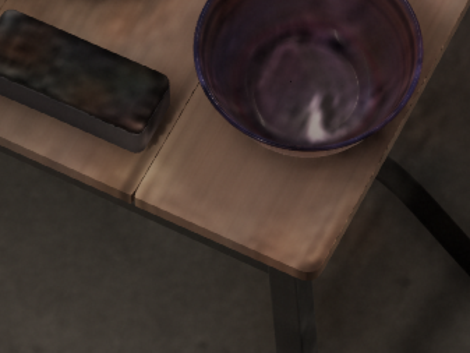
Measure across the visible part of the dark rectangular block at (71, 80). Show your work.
True span ≈ 5.8 cm
Edge pixels: (56, 118), (89, 41)
Span in the image = sqrt((89 - 56)^2 + (118 - 41)^2) = 84 px
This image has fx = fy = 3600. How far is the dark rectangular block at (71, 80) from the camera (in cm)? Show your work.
Depth = focal length * true span / span in the image = 3600 * 5.8 / 84 = 248.6 cm
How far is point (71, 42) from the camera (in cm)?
251.5
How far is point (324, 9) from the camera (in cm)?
254.1
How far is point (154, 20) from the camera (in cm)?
256.1
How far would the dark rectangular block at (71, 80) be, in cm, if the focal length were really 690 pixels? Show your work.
Depth = focal length * true span / span in the image = 690 * 5.8 / 84 = 47.6 cm
